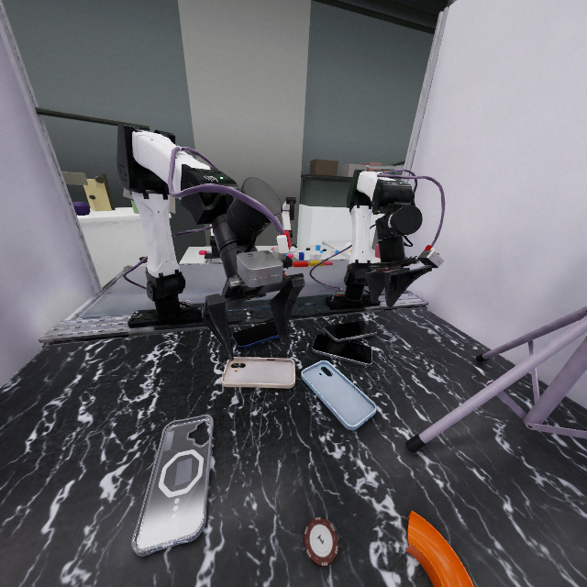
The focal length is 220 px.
Q: What depth does the camera see the black phone near (361,328) at?
A. 19.1cm
B. 118.4cm
C. 64.4cm
D. 35.1cm
A: C. 64.4cm
Q: What depth does the camera see the clear phone case near (179,513) at?
A. 27.2cm
B. 57.1cm
A: A. 27.2cm
Q: What depth does the camera see the surface at (60,182) at?
A. 32.1cm
B. 16.0cm
C. 64.4cm
A: C. 64.4cm
Q: What depth does the camera see the cream phone case near (284,372) at?
A. 48.7cm
B. 93.1cm
C. 178.2cm
A: A. 48.7cm
Q: What depth does the camera see the small reddish white disc near (316,539) at?
A. 25.7cm
B. 44.8cm
A: A. 25.7cm
